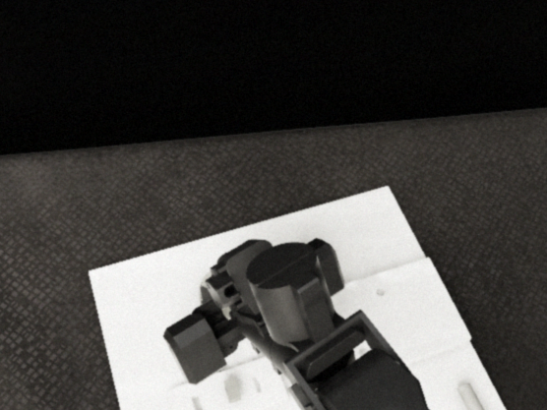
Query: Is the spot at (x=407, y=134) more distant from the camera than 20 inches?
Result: Yep.
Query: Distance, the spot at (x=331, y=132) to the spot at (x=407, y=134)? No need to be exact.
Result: 4 inches.
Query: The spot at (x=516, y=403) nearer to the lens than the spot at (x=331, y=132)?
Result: Yep.
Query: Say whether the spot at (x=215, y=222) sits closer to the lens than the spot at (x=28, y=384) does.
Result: Nope.
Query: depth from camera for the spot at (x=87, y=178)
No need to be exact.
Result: 30 inches.
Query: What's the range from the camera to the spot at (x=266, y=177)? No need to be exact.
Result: 31 inches.
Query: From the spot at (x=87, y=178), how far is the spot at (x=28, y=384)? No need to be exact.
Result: 10 inches.
